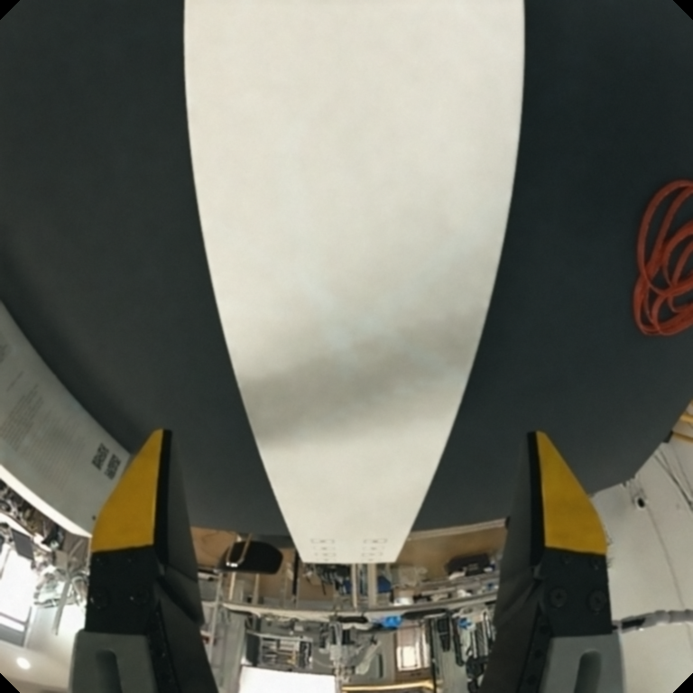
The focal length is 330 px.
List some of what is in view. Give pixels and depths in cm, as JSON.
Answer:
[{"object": "long white box", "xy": [316, 275], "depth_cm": 6.4}]

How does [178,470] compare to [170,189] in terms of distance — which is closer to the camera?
[178,470]

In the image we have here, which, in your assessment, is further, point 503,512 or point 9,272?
point 503,512

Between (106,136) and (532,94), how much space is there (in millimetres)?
235

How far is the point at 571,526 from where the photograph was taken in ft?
0.192

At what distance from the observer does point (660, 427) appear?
30.0 cm

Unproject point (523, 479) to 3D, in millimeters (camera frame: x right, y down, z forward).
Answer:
(53, 40, 83)

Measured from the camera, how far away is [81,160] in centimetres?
13.0

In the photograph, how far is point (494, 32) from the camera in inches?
1.32

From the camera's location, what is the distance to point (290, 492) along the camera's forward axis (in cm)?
11.7

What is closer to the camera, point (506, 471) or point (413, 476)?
point (413, 476)

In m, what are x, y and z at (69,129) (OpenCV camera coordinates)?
(-0.168, -0.131, 0.116)

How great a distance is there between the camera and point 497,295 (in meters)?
0.190

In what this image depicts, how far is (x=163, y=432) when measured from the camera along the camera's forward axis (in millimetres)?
94

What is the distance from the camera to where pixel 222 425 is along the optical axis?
0.267 meters

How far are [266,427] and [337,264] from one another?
0.054m

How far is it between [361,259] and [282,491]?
9.5 cm

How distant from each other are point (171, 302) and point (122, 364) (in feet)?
0.293
